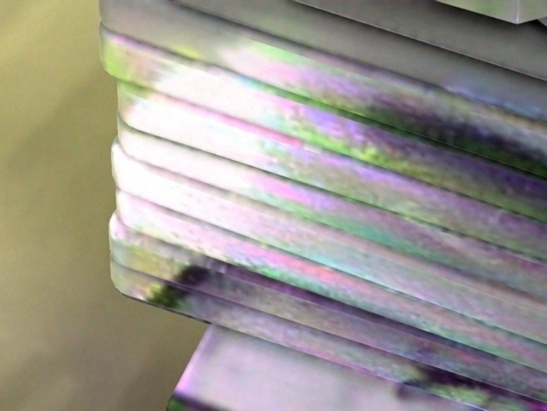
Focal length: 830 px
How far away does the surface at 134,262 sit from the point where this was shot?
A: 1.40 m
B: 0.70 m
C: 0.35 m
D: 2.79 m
C
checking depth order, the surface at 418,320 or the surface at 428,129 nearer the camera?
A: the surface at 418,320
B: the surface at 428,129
B
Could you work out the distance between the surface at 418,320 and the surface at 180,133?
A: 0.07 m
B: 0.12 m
B
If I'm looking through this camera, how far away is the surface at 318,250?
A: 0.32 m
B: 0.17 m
A
